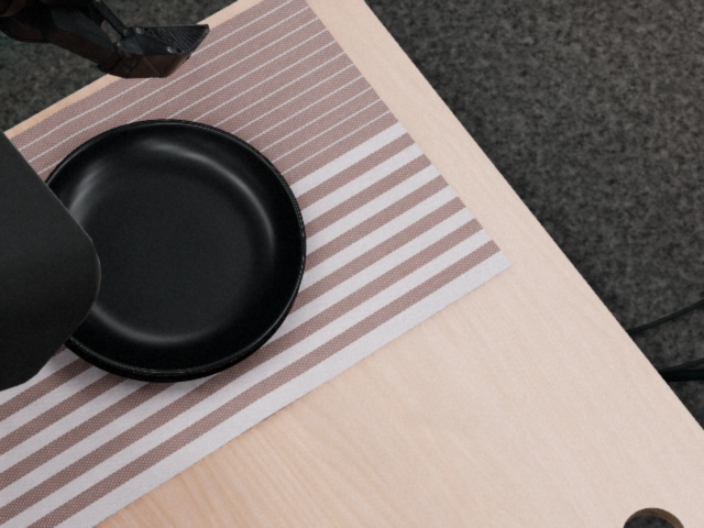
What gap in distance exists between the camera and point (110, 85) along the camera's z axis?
1.717 metres

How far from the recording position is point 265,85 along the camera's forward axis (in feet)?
5.666

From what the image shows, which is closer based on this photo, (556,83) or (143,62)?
(143,62)

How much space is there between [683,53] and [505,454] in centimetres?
93.3

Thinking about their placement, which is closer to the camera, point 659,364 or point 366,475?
point 366,475

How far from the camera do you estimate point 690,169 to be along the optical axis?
2370mm

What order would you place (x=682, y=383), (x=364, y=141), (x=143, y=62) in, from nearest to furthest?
1. (x=143, y=62)
2. (x=364, y=141)
3. (x=682, y=383)

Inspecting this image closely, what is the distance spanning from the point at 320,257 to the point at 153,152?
15.2 cm

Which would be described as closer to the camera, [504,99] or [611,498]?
[611,498]

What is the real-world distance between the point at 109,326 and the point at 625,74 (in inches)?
38.36

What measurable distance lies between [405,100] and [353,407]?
0.266 m

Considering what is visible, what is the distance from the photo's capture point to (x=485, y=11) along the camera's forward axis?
7.981 feet

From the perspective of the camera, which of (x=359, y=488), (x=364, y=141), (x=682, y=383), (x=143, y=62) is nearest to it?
(x=143, y=62)

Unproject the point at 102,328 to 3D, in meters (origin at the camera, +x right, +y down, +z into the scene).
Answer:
(-0.185, 0.048, 1.606)

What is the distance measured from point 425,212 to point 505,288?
87 millimetres

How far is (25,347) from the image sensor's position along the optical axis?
757 mm

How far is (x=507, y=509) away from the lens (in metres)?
1.600

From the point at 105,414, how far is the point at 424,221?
0.292 m

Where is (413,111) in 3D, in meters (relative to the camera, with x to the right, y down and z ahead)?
(0.049, -0.122, 1.729)

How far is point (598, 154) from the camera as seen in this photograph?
7.773ft

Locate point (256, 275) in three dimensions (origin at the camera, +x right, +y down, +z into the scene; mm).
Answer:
(-72, 9, 1634)

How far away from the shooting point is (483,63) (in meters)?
2.405

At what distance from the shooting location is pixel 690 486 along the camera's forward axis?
1.617 m
